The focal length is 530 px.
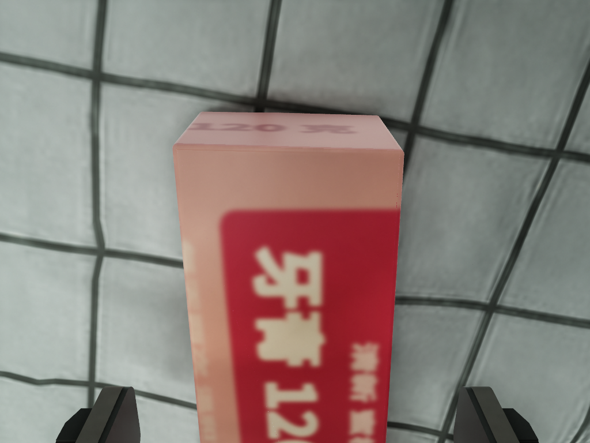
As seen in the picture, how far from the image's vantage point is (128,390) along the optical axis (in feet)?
0.44

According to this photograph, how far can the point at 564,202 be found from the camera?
0.467 ft

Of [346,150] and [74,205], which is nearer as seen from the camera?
[346,150]

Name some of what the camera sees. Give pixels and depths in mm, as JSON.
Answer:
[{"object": "toothpaste box", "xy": [286, 237], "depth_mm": 107}]

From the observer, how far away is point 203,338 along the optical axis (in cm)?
11.7

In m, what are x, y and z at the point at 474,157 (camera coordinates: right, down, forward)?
(0.045, -0.016, 0.133)

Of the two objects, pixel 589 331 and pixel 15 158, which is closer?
pixel 15 158

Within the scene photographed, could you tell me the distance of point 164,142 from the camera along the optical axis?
0.432 ft

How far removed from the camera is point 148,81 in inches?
4.91

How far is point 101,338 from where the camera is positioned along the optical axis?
0.16 meters

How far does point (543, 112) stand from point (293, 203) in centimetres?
7.0

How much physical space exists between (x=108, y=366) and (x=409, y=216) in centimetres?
10.2

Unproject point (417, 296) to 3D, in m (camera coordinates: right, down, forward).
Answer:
(0.035, 0.021, 0.150)

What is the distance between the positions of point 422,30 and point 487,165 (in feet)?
0.12

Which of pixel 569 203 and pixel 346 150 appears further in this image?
pixel 569 203

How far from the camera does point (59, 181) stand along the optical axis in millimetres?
136

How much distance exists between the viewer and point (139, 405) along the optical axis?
0.550ft

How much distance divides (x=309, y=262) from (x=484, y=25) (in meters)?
0.07
